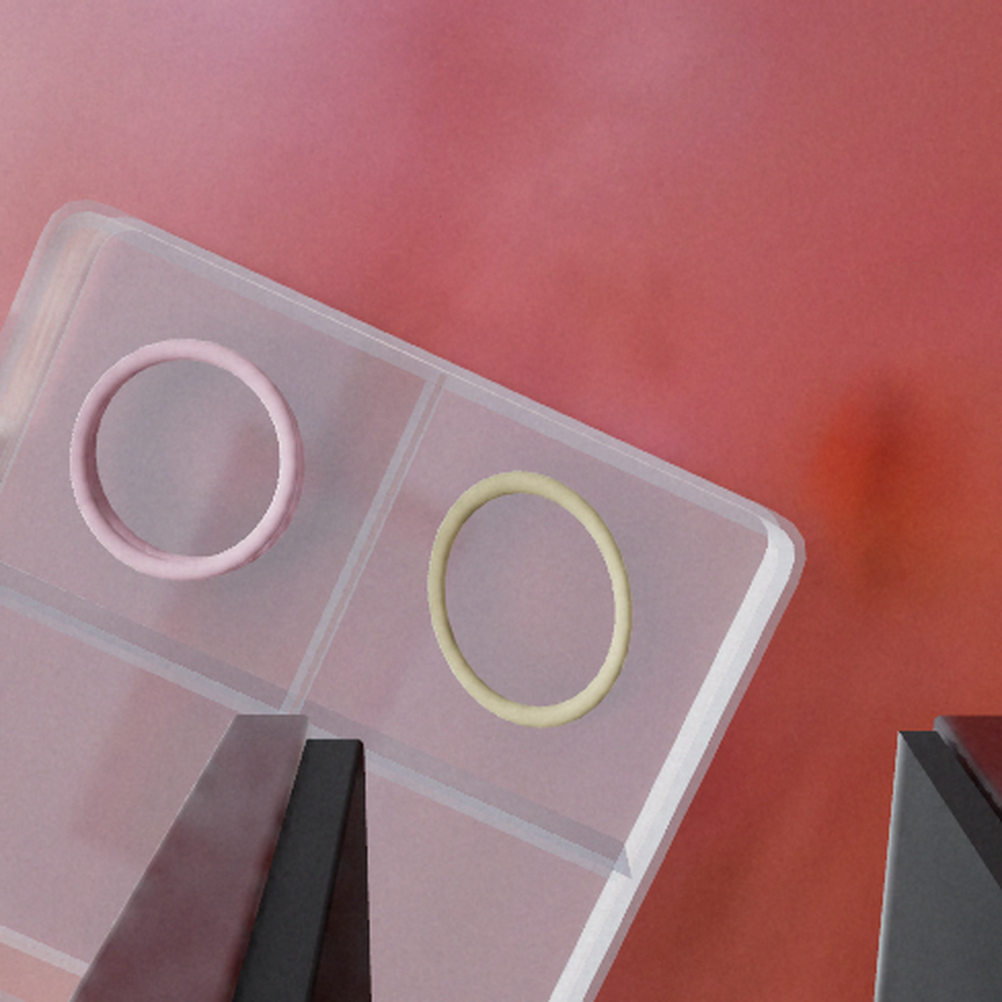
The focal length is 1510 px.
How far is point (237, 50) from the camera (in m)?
0.13
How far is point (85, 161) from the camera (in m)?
0.13
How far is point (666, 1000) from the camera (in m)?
0.14
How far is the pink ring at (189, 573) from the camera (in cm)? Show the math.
Actual span ≈ 2.1 cm
Opposite edges: (184, 339), (184, 581)
Apparent span = 581 - 339 = 242 px
Distance = focal length * actual span / apparent span = 1510 * 2.1 / 242 = 13.1 cm
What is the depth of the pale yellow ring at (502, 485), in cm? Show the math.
Actual span ≈ 2.3 cm
Opposite edges: (514, 472), (546, 726)
Apparent span = sqrt((546 - 514)^2 + (726 - 472)^2) = 256 px
Distance = focal length * actual span / apparent span = 1510 * 2.3 / 256 = 13.6 cm
